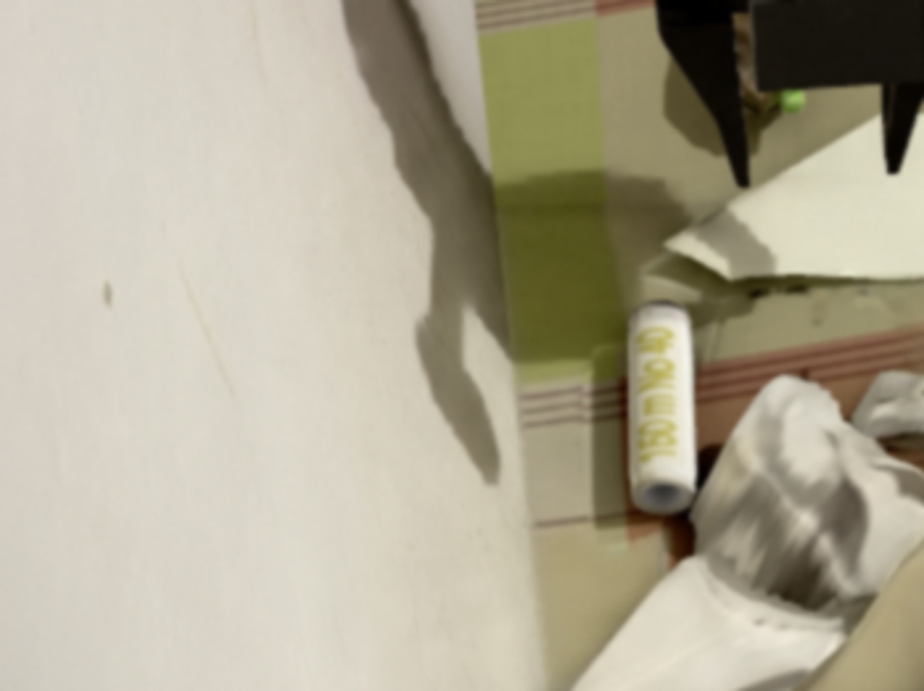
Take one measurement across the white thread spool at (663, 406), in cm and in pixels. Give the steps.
True size ≈ 1.9 cm
Edges: (628, 408), (693, 406)
Apparent size = sqrt((693 - 628)^2 + (408 - 406)^2) = 65 px
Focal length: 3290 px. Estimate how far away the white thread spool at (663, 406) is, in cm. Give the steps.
Distance from the camera = focal length * true size / apparent size = 3290 * 1.9 / 65 = 96.2 cm
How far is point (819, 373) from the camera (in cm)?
97.6
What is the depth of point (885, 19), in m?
0.81
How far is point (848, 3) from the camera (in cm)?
81.1
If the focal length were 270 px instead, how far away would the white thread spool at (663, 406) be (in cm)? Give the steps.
Distance from the camera = focal length * true size / apparent size = 270 * 1.9 / 65 = 7.9 cm
